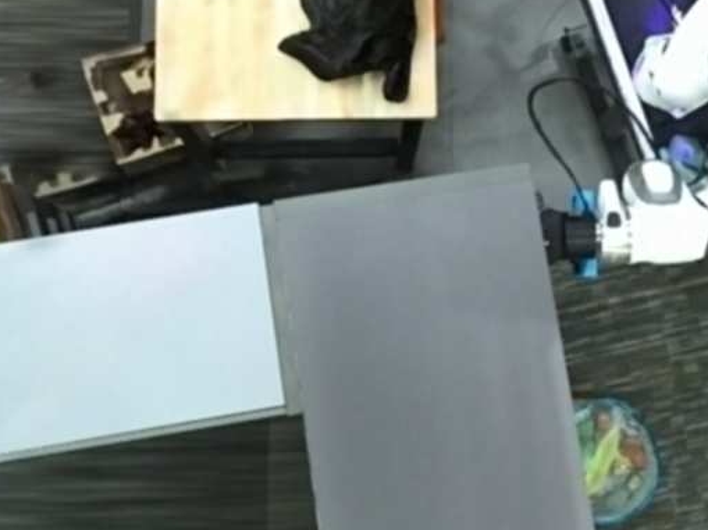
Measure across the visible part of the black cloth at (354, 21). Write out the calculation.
Real size: about 25.6 cm
Edge pixels: (300, 5), (415, 41)
Size in the image = sqrt((415 - 300)^2 + (41 - 5)^2) = 121 px
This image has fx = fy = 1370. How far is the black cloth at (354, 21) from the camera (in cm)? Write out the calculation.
Distance = focal length * real size / size in the image = 1370 * 25.6 / 121 = 289.9 cm
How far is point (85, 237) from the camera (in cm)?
197.3
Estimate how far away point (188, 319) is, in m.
1.960
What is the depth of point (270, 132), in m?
3.831
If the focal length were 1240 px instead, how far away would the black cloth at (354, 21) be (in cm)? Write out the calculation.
Distance = focal length * real size / size in the image = 1240 * 25.6 / 121 = 262.3 cm
